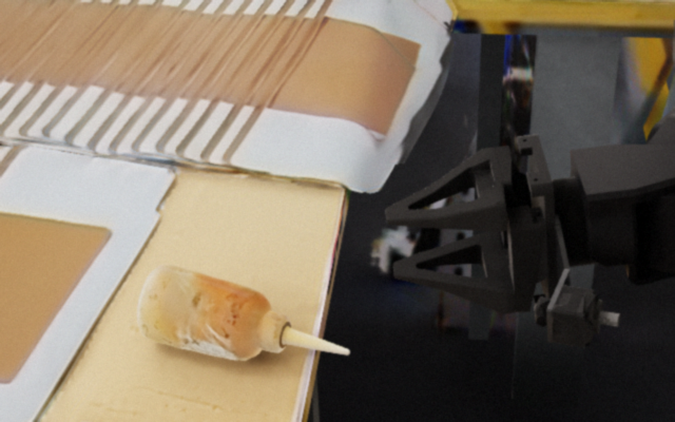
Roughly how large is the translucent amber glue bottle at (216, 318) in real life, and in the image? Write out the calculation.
True span ≈ 10.2 cm
Opposite edges: (139, 296), (263, 331)
Span in pixels = √((263 − 139)² + (331 − 296)²) = 129 px
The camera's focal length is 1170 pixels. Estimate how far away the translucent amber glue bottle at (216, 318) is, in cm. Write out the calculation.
Distance from the camera = focal length × true span / span in pixels = 1170 × 10.2 / 129 = 92.5 cm
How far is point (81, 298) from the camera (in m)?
0.99
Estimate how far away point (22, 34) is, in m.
1.40
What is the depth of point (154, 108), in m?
1.24
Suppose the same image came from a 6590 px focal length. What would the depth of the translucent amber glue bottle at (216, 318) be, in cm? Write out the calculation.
Distance from the camera = focal length × true span / span in pixels = 6590 × 10.2 / 129 = 521.1 cm
